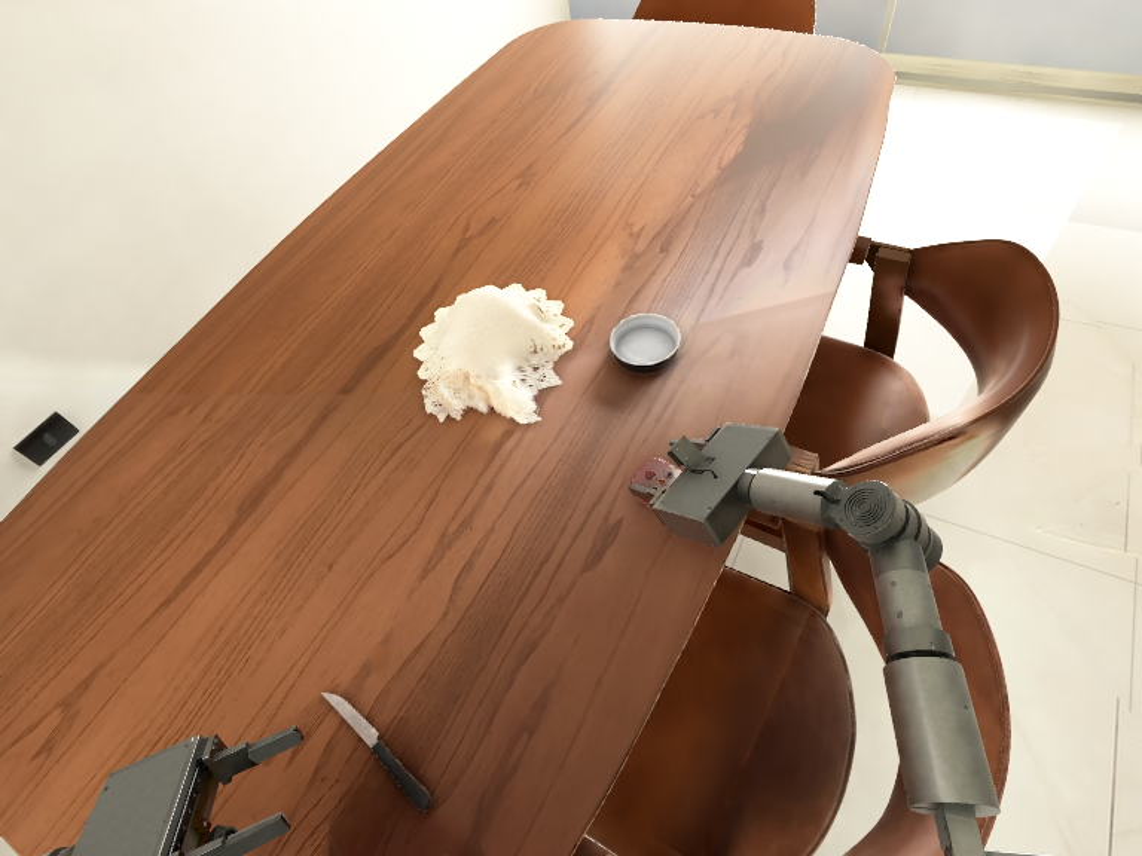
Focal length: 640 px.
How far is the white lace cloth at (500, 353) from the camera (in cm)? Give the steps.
True size ≈ 25.9 cm
Edges: (413, 352), (562, 355)
Apparent size = sqrt((562 - 413)^2 + (355 - 352)^2) = 149 px
Distance = focal length * true size / apparent size = 640 * 25.9 / 149 = 111.2 cm
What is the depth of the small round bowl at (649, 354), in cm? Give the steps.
True size ≈ 11.2 cm
Edges: (609, 344), (679, 344)
Apparent size = 679 - 609 = 70 px
Distance = focal length * true size / apparent size = 640 * 11.2 / 70 = 102.4 cm
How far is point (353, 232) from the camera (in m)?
1.327
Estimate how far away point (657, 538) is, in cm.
84.1
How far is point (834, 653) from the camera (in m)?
0.988
